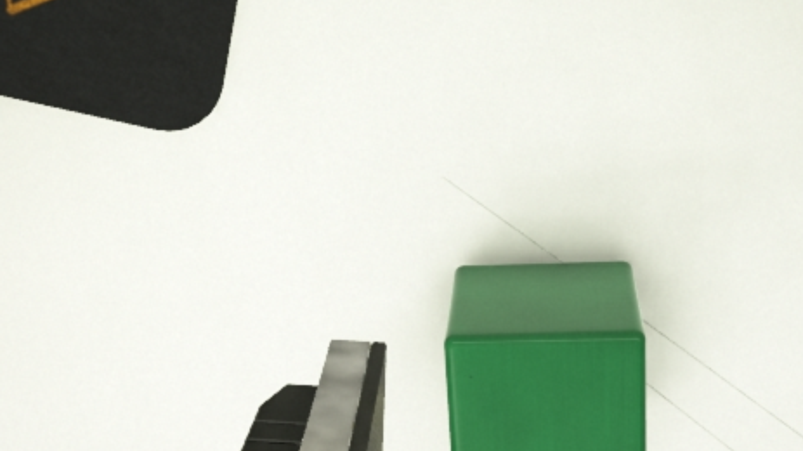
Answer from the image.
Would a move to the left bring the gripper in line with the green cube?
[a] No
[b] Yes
b
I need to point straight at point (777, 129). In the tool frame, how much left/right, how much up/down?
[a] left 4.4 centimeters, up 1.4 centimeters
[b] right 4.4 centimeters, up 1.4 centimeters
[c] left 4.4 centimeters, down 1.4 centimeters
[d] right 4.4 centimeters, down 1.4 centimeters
d
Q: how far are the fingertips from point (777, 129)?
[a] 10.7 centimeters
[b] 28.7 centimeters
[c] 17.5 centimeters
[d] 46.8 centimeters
c
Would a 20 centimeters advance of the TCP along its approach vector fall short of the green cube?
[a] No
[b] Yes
a
